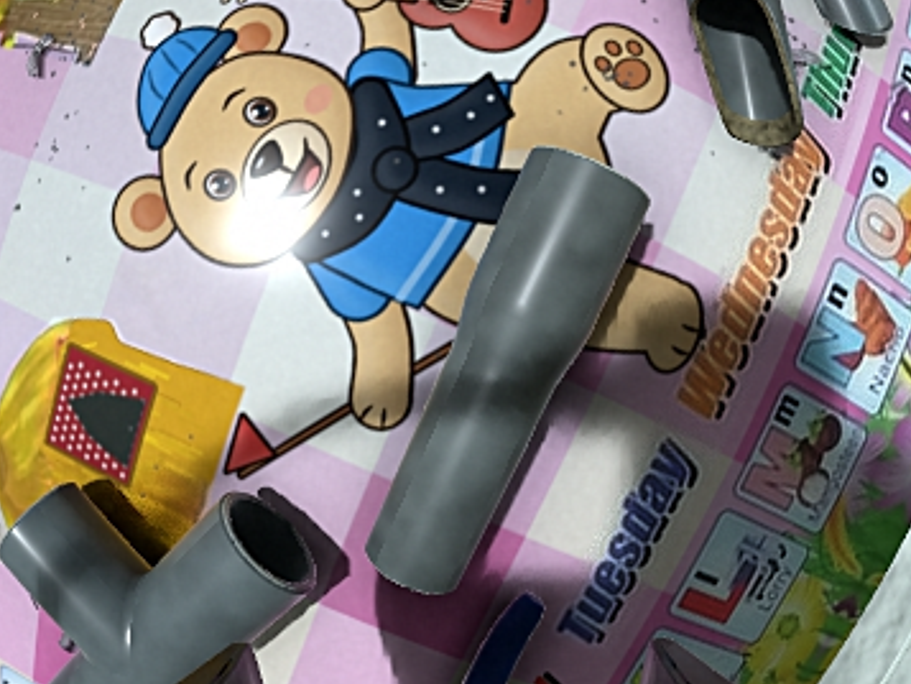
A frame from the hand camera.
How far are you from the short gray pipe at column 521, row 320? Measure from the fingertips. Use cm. 6.1
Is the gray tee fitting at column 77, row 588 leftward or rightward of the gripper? left
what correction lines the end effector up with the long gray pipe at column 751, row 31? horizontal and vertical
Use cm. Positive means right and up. (7.0, 11.2)
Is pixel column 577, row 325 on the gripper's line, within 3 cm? no
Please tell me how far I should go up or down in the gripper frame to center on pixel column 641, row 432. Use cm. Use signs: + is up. 1.8
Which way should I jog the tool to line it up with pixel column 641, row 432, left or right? right
